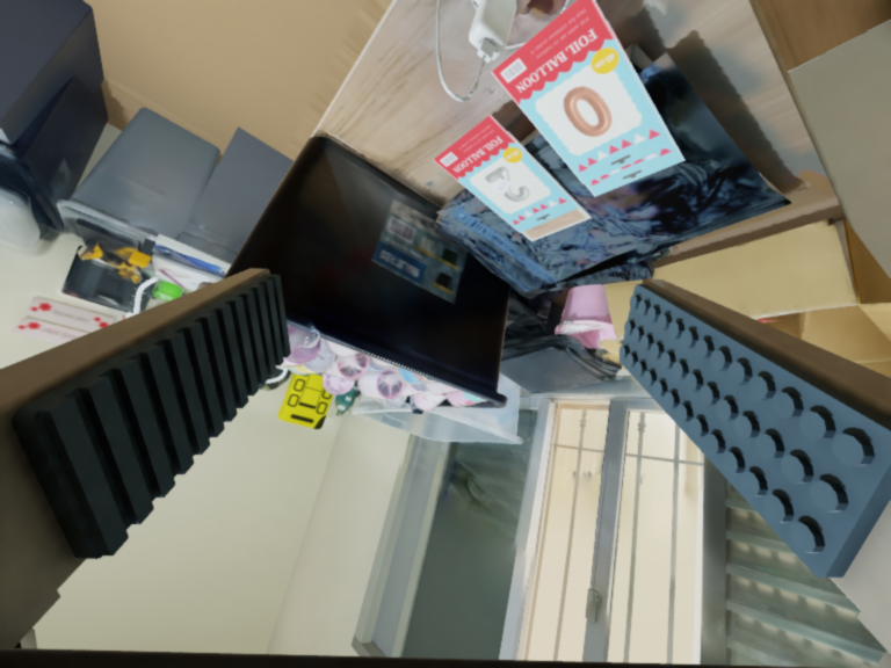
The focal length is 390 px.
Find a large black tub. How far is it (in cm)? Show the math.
Location: (393, 273)
Edge pixels: (267, 205), (502, 352)
Span in pixels = √((502 - 267)² + (352 - 205)²) = 277 px
Physical span ≈ 52.5 cm
Depth = focal length · physical span / span in pixels = 390 · 52.5 / 277 = 73.9 cm
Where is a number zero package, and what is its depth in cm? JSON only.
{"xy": [624, 174], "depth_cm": 55.1}
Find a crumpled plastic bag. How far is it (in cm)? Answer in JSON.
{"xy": [628, 212], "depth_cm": 63.0}
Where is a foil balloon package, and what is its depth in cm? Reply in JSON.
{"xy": [551, 229], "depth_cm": 69.5}
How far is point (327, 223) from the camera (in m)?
0.671
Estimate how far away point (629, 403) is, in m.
1.096
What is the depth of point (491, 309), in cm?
85.1
